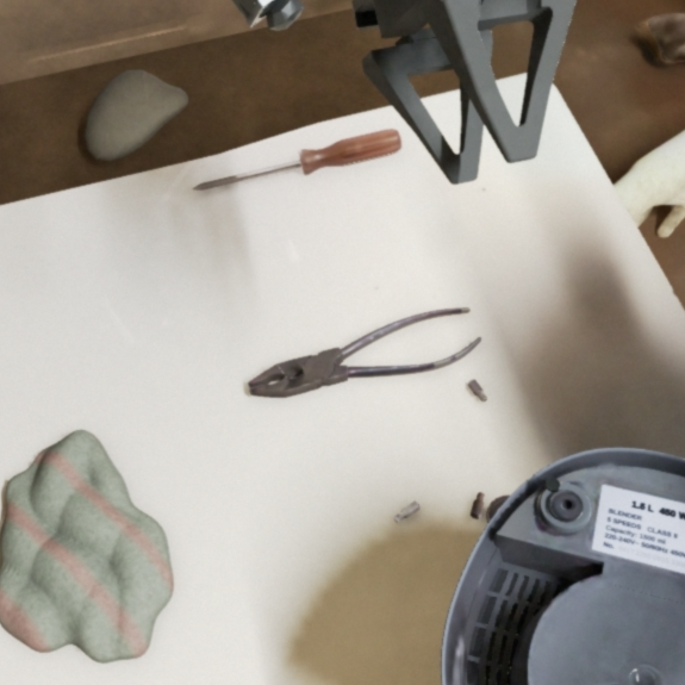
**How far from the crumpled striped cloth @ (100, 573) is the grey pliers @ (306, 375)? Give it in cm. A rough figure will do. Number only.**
20

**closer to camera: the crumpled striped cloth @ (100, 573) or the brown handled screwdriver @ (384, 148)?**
crumpled striped cloth

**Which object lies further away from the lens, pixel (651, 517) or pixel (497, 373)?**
pixel (497, 373)

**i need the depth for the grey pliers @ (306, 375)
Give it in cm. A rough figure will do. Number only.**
62

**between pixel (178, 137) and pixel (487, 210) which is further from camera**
pixel (178, 137)

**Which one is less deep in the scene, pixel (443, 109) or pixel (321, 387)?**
pixel (321, 387)

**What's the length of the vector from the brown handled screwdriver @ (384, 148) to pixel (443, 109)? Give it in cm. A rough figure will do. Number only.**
9

